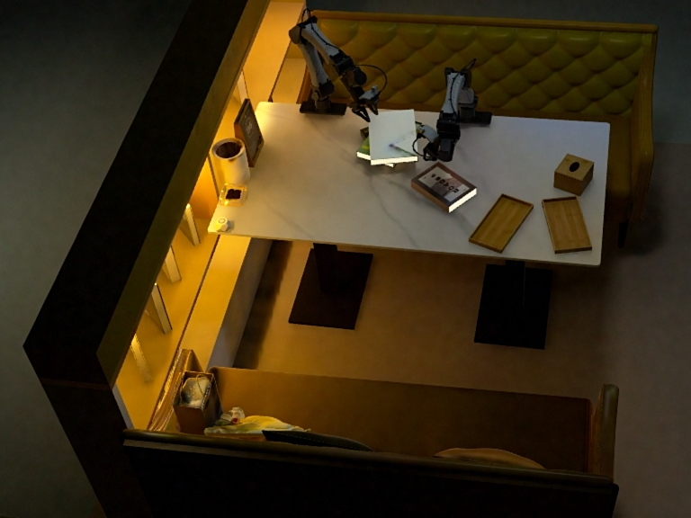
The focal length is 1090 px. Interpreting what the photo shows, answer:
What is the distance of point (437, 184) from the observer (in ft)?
14.013

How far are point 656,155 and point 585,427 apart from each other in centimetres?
203.5

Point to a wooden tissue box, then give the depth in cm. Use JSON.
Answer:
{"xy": [577, 167], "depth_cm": 427.1}

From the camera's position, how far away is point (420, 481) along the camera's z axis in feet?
10.971

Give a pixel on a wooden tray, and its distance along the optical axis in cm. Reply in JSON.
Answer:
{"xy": [560, 231], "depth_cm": 408.2}

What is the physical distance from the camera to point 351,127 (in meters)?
4.614

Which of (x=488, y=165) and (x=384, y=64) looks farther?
(x=384, y=64)

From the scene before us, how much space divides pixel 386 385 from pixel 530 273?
1.184m

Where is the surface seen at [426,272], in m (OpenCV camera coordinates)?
(0.370, 0.064, 5.014)

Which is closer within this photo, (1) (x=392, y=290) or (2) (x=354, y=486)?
(2) (x=354, y=486)

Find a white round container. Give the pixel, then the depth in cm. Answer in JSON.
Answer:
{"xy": [227, 160], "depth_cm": 430.9}

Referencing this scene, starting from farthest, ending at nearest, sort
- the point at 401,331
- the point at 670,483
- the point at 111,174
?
the point at 401,331 > the point at 670,483 > the point at 111,174

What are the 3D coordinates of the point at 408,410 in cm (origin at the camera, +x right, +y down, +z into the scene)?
(23.0, 55.0, 396.5)

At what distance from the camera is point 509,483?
327.1cm

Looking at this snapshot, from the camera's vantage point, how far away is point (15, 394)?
4.751 m

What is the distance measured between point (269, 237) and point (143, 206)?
2.003ft

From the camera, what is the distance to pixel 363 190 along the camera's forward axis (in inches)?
170.97

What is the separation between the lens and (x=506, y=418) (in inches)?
153.64

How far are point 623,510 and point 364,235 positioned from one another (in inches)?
55.91

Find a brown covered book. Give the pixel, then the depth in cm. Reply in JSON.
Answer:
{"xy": [457, 188], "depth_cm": 424.7}

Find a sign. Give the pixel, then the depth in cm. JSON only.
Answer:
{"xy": [246, 117], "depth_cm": 441.1}

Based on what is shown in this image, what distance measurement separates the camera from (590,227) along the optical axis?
4.089 meters
